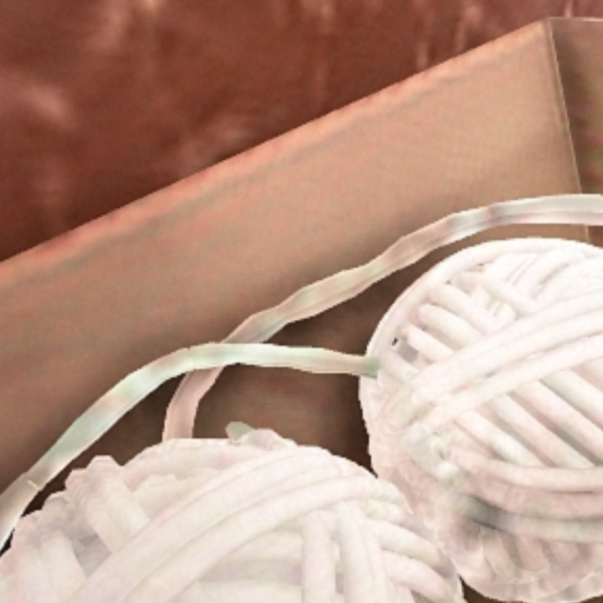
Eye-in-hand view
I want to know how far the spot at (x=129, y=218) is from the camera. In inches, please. Roughly 4.0 inches.
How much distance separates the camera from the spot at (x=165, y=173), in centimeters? Roughly 13.7 centimeters.
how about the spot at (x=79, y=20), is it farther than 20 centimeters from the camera No.
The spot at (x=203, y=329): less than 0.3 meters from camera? Yes.
